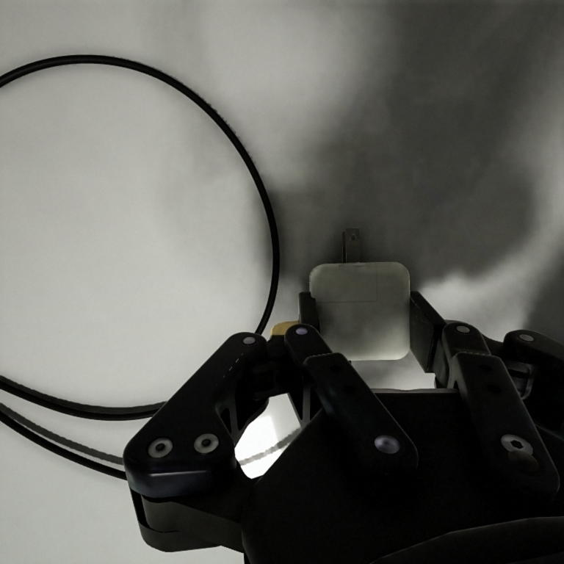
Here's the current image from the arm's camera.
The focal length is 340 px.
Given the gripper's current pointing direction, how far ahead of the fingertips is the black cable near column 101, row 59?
It's 45 mm.
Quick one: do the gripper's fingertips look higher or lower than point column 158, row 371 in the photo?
The gripper's fingertips are higher in the photo.
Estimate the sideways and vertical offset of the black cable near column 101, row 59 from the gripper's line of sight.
About 128 mm left and 115 mm up.
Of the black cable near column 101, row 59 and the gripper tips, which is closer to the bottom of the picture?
The gripper tips are nearer the bottom of the picture than the black cable near column 101, row 59.
